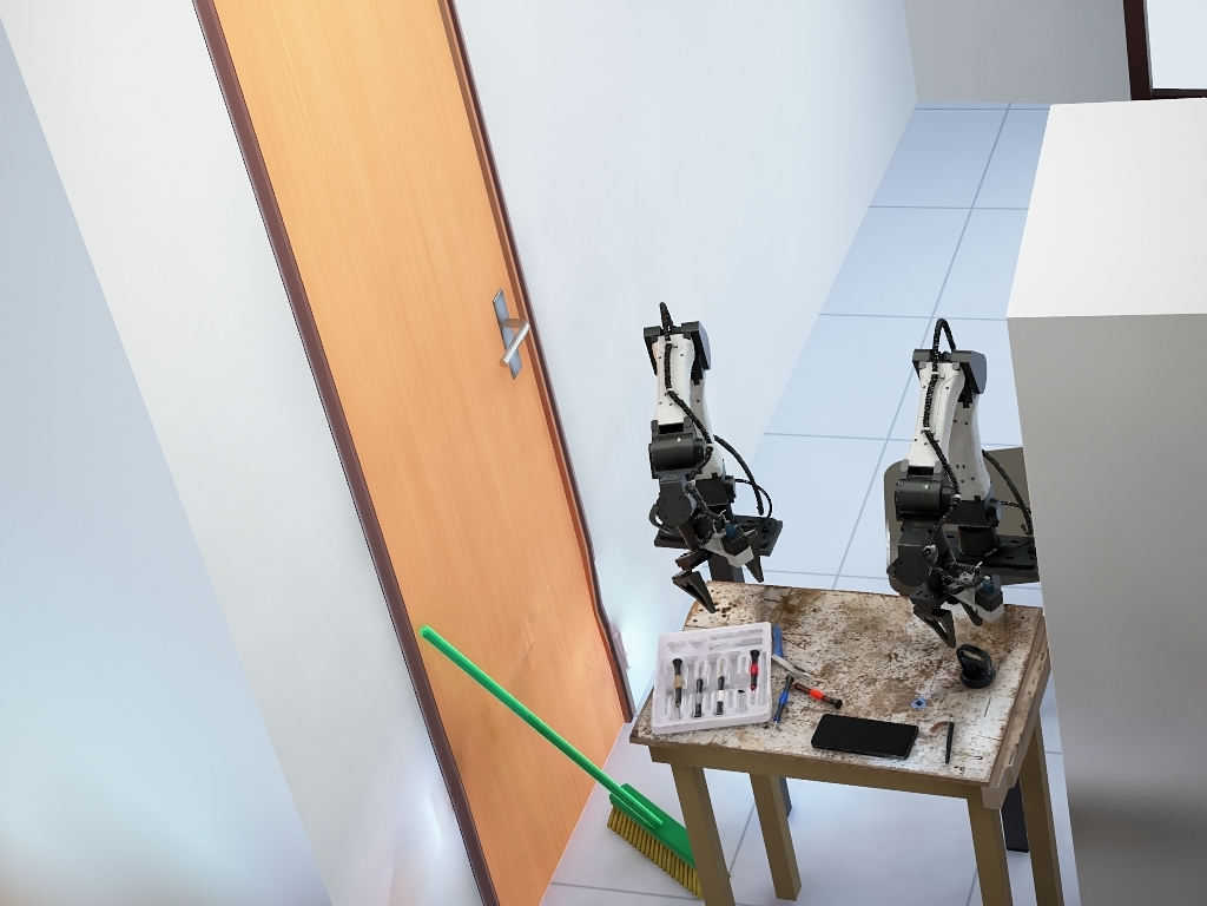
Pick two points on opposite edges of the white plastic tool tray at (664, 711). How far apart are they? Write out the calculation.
Physical span ≈ 18.6 cm
Opposite edges: (654, 684), (769, 671)
Span in pixels = √((769 − 654)² + (684 − 671)²) = 116 px
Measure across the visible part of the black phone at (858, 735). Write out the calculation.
Physical span ≈ 15.8 cm
Opposite edges: (815, 729), (914, 743)
Span in pixels = √((914 − 815)² + (743 − 729)²) = 100 px
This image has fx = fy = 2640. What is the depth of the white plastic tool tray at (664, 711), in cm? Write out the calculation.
Distance = focal length × physical span / span in pixels = 2640 × 18.6 / 116 = 423.3 cm
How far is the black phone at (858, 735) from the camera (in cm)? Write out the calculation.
Distance = focal length × physical span / span in pixels = 2640 × 15.8 / 100 = 417.1 cm
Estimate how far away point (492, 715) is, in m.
4.642
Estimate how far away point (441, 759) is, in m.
4.432
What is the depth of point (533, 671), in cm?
479.9
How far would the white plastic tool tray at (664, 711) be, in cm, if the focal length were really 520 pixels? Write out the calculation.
Distance = focal length × physical span / span in pixels = 520 × 18.6 / 116 = 83.4 cm
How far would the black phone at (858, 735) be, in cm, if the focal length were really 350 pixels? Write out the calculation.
Distance = focal length × physical span / span in pixels = 350 × 15.8 / 100 = 55.3 cm
